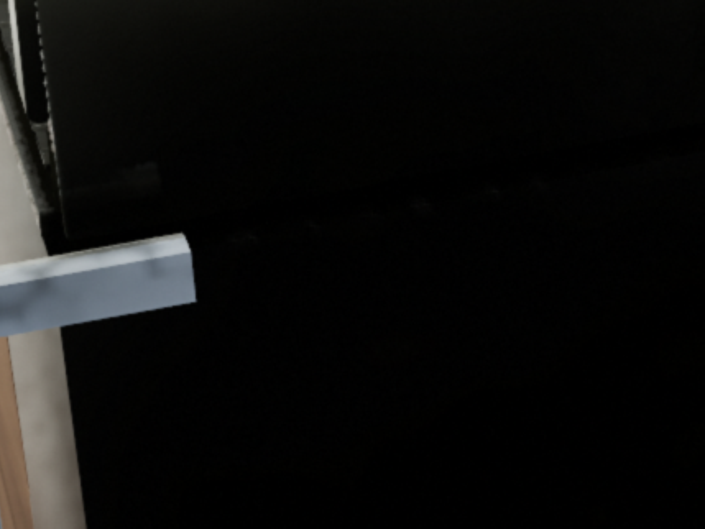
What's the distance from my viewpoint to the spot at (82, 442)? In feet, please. 11.0 ft
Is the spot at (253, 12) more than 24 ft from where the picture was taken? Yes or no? no
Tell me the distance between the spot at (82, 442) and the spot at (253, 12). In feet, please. 1.5 ft
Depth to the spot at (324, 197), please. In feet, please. 10.9 ft
